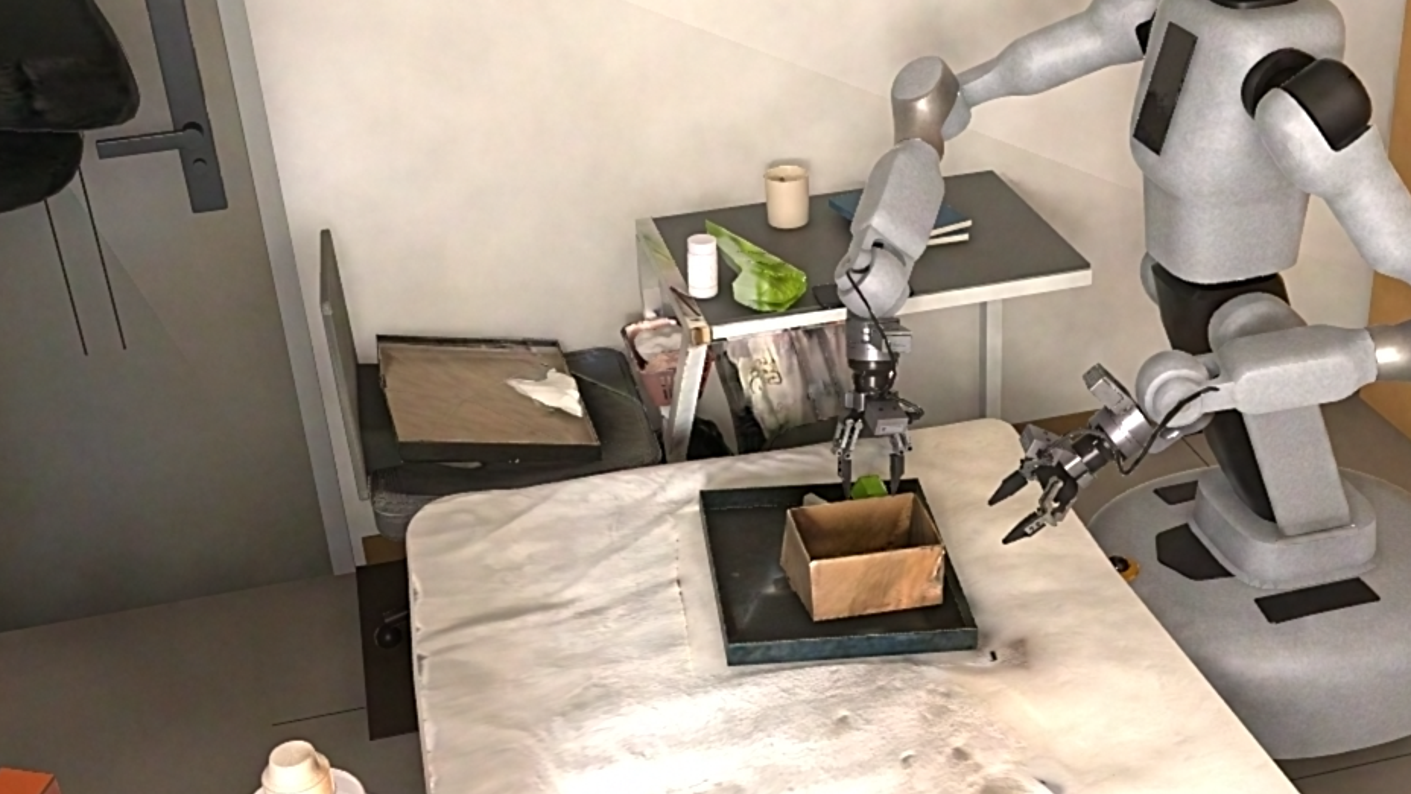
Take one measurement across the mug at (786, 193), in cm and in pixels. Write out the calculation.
Physical span ≈ 11.4 cm
Edges: (786, 165), (786, 228)
Apparent span = 228 - 165 = 63 px
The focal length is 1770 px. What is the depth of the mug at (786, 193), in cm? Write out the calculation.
Distance from the camera = focal length × physical span / apparent span = 1770 × 11.4 / 63 = 320.3 cm
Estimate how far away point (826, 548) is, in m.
2.53
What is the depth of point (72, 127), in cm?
272.4
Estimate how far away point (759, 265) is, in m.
2.80
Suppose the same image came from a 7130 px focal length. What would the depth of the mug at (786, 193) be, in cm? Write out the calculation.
Distance from the camera = focal length × physical span / apparent span = 7130 × 11.4 / 63 = 1290.2 cm
